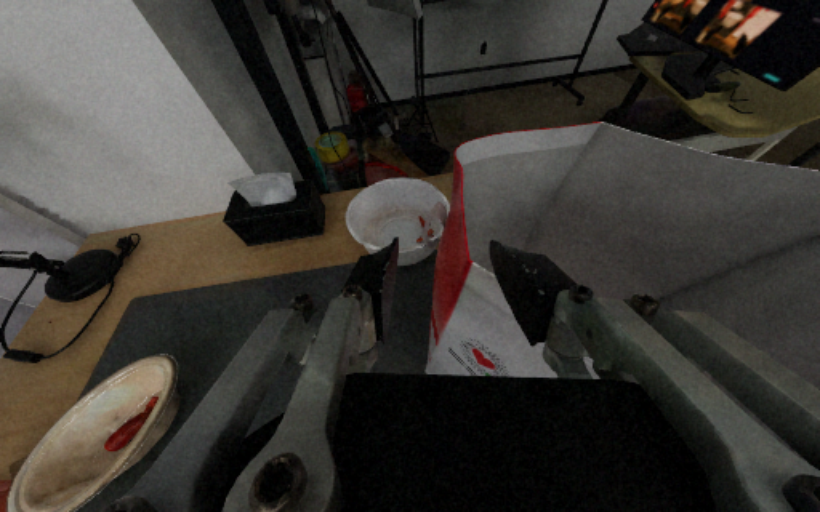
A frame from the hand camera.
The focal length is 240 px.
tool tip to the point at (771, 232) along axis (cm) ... 10.8
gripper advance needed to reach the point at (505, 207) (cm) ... 20.6
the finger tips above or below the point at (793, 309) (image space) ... above
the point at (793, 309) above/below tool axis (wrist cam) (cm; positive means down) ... 7.6
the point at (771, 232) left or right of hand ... right
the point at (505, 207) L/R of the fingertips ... right
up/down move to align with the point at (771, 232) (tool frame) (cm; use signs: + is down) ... 2.5
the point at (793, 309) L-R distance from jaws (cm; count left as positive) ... -30.0
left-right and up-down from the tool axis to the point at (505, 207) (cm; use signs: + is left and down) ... [-10.0, 2.7]
